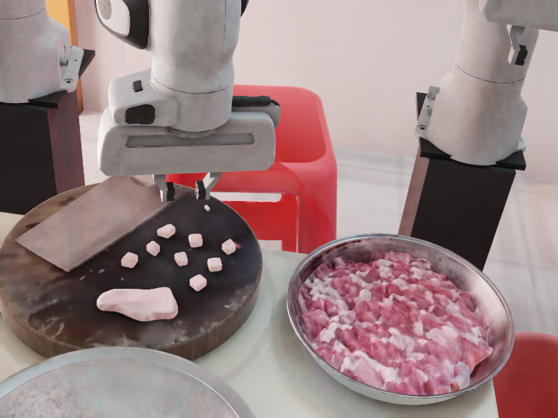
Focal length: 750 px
Input: How far back from the lens is the spot at [281, 164]? Tell me briefly.
Output: Its depth is about 1160 millimetres.
Input: Give me the depth of the steel cleaver at [142, 199]. Tell me briefly.
Output: 994 millimetres.
Input: How far off is the spot at [346, 129] from whoever took this picture? Tell me briefly.
Output: I'd estimate 2030 millimetres.
